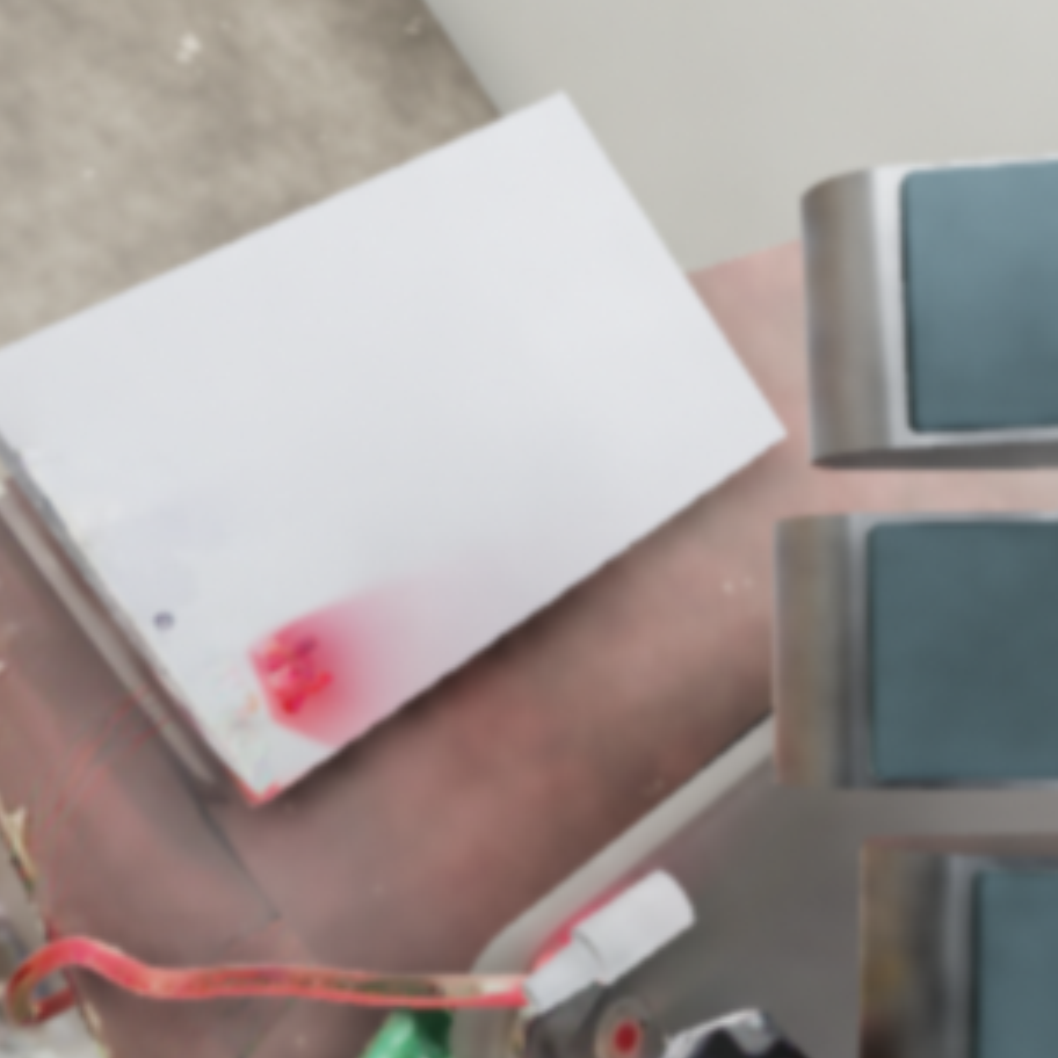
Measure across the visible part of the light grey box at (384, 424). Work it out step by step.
True span ~ 8.3 cm
Edges: (251, 233), (521, 619)
Span in the image = sqrt((521 - 251)**2 + (619 - 233)**2) = 471 px
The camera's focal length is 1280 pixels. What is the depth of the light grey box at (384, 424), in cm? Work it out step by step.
Distance = focal length * true span / span in the image = 1280 * 8.3 / 471 = 22.6 cm
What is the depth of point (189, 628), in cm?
20.8
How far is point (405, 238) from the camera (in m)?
0.238
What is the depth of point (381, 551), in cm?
22.4
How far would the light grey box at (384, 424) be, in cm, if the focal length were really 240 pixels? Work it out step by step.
Distance = focal length * true span / span in the image = 240 * 8.3 / 471 = 4.2 cm
